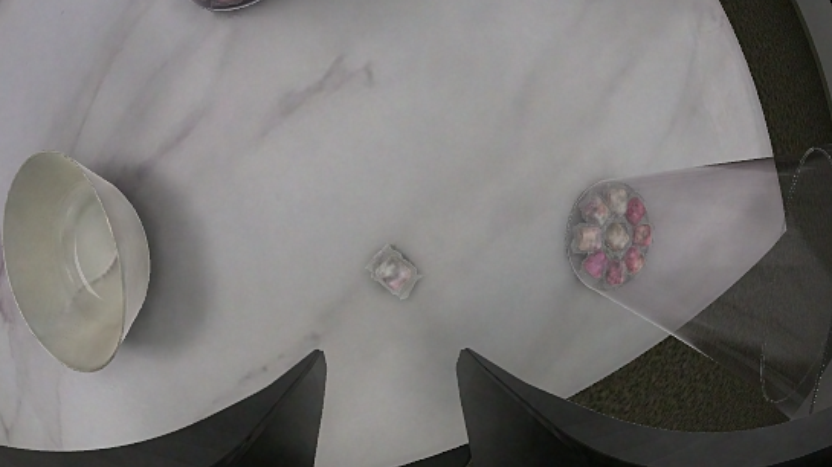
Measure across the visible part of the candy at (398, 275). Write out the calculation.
Actual size ≈ 2.5 cm
Edges: (374, 256), (413, 287)
Apparent size = sqrt((413 - 374)^2 + (287 - 256)^2) = 50 px
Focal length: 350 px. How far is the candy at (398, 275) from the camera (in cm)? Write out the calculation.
Distance = focal length * actual size / apparent size = 350 * 2.5 / 50 = 17.5 cm
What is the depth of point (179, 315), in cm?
18.3
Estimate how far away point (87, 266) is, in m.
0.178
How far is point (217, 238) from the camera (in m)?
0.178
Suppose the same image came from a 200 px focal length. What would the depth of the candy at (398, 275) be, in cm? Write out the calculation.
Distance = focal length * actual size / apparent size = 200 * 2.5 / 50 = 10.0 cm
